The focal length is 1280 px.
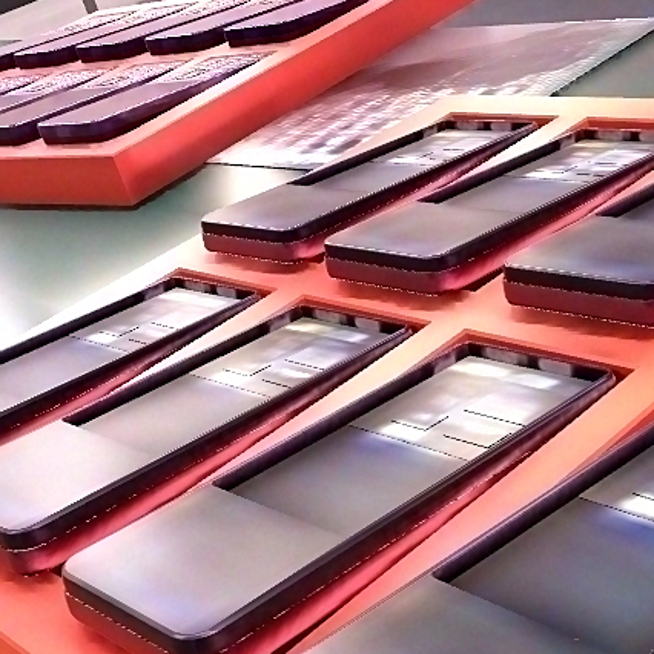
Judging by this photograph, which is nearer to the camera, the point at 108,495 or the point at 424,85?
the point at 108,495

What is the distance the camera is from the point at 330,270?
382mm

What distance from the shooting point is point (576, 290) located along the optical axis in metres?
0.312

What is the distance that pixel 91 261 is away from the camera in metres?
0.568

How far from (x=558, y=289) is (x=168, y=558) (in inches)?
4.78

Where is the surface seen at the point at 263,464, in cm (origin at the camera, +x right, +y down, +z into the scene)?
(-1.5, 3.2, 29.3)

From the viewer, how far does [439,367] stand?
0.326 meters

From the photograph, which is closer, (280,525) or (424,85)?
(280,525)

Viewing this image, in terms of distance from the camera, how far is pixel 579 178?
40.4cm

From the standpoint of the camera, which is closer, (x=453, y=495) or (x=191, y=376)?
(x=453, y=495)

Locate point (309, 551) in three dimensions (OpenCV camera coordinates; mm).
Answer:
(-3, 44, 246)

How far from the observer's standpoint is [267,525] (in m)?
0.260

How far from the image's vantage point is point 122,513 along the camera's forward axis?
0.295 m

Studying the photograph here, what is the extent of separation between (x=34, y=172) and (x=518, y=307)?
1.260 ft

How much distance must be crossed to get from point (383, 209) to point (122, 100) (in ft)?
0.931

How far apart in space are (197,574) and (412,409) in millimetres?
80

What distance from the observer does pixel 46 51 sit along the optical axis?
86.1 cm

